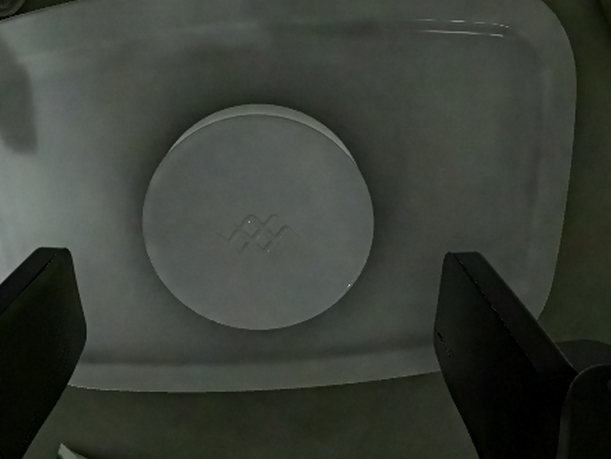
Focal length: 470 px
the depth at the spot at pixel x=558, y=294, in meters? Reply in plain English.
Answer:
The distance between the lens and the spot at pixel x=558, y=294 is 0.160 m.
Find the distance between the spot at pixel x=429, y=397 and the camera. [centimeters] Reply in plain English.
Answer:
In this image, the depth of the spot at pixel x=429, y=397 is roughly 17.5 cm.
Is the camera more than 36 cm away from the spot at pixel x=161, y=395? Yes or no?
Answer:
No
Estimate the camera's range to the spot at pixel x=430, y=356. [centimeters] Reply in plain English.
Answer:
The spot at pixel x=430, y=356 appears at a camera distance of 12.6 cm.
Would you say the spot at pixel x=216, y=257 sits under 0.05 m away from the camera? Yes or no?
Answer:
No
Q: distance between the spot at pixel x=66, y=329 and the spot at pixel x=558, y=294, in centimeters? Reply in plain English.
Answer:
The actual distance between the spot at pixel x=66, y=329 and the spot at pixel x=558, y=294 is close to 16.4 cm.
